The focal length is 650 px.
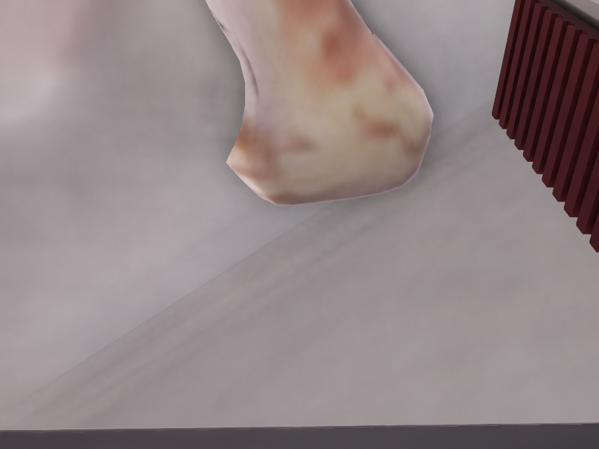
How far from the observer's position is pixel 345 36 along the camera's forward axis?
5.69 inches

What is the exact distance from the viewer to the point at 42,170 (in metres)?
0.168

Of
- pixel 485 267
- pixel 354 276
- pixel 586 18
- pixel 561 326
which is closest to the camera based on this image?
pixel 586 18

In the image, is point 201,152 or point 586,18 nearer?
point 586,18

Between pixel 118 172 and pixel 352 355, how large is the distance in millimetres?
77

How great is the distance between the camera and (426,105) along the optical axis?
163 millimetres

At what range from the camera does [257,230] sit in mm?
191

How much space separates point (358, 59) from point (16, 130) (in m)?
0.085

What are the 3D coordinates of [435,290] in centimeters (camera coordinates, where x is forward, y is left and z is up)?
(16.5, -3.4, -1.7)

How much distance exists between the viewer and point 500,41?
0.563ft

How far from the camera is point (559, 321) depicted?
0.142 meters

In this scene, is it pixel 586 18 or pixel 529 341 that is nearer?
pixel 586 18

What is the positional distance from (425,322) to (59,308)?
0.351 ft

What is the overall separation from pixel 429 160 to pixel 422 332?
53 millimetres

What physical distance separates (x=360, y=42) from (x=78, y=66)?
0.067 metres

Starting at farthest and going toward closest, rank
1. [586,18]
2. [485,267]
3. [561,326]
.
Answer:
[485,267] > [561,326] > [586,18]

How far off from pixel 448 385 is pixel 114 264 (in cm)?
9.9

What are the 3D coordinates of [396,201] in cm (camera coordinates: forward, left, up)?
(18.9, -2.8, 0.7)

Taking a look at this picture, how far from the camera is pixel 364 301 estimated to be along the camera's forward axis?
0.175 m

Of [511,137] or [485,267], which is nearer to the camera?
[511,137]

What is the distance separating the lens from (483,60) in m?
0.174

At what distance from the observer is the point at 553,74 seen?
9.2cm

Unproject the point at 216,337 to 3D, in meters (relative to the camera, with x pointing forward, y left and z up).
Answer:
(0.197, 0.025, -0.034)
